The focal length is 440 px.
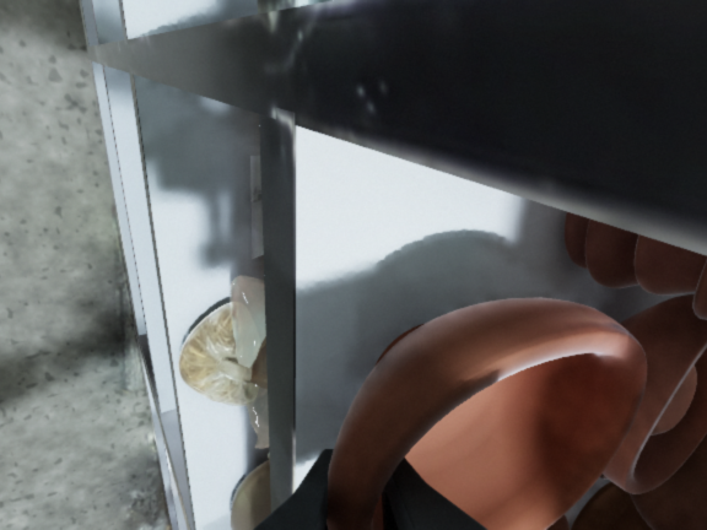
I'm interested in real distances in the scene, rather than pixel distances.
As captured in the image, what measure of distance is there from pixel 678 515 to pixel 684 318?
152 mm

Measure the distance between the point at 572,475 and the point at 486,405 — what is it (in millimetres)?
36

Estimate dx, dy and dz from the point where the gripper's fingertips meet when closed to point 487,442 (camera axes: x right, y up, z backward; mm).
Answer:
(51, -6, -30)

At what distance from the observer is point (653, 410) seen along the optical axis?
7.50 inches

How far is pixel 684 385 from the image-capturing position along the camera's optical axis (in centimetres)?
23.3

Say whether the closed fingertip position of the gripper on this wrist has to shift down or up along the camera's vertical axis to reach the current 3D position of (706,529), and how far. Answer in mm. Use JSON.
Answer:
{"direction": "down", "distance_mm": 94}

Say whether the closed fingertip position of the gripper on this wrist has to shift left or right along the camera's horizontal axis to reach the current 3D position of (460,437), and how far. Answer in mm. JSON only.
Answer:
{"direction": "right", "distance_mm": 40}

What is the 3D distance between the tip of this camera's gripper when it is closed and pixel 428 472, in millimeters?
39

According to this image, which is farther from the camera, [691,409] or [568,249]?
[691,409]

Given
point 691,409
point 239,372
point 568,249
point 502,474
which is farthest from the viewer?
point 239,372

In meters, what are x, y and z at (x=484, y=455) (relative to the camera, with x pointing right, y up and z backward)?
(0.050, -0.073, -0.168)

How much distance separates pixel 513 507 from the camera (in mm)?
160

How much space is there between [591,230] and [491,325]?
0.309 ft

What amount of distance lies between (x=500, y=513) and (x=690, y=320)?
12.4 cm

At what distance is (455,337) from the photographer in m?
0.104

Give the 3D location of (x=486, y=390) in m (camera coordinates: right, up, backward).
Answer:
(0.050, -0.047, -0.164)

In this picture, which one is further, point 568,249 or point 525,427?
point 568,249

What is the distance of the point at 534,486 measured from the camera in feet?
0.527

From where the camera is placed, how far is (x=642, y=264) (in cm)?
16.4

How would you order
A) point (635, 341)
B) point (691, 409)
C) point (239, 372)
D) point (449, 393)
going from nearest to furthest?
point (449, 393)
point (635, 341)
point (691, 409)
point (239, 372)

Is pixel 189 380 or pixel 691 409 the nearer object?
pixel 691 409

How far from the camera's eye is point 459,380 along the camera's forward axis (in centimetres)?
9.5

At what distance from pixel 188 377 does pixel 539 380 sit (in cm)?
38.6

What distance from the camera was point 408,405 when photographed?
0.096m

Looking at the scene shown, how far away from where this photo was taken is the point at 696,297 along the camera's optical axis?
0.502ft

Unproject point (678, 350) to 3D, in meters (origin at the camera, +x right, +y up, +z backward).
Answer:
(0.142, -0.037, -0.192)

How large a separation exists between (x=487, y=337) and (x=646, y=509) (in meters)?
0.281
